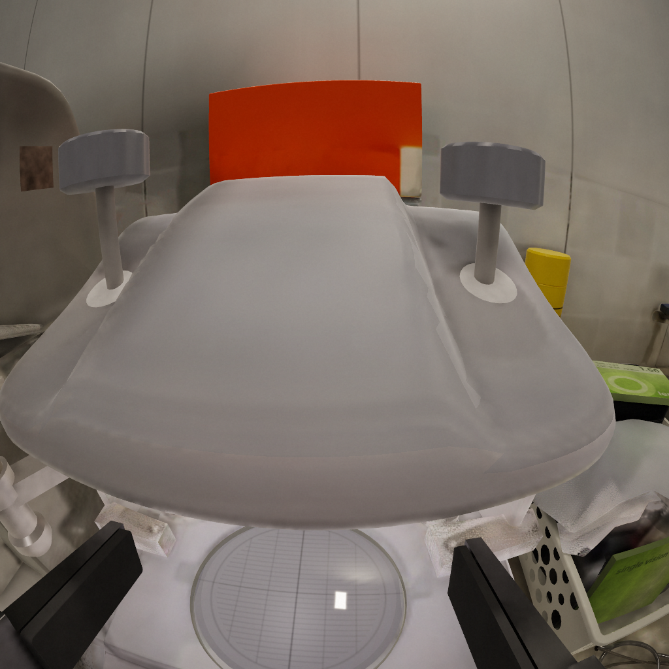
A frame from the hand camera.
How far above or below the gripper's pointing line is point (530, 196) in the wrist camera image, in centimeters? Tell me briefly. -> A correction of 8.8 cm up.
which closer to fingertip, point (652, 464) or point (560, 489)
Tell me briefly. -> The answer is point (560, 489).
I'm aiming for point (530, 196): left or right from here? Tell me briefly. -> Right, judging by the image.
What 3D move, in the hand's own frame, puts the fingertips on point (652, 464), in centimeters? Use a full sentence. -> Move the gripper 23.9 cm right, 4.3 cm down and 9.0 cm forward.
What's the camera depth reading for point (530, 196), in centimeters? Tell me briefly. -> Looks like 6.9 cm.
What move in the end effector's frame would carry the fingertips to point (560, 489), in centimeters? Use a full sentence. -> It's 15.4 cm right, 4.8 cm down and 10.1 cm forward in the gripper's frame.
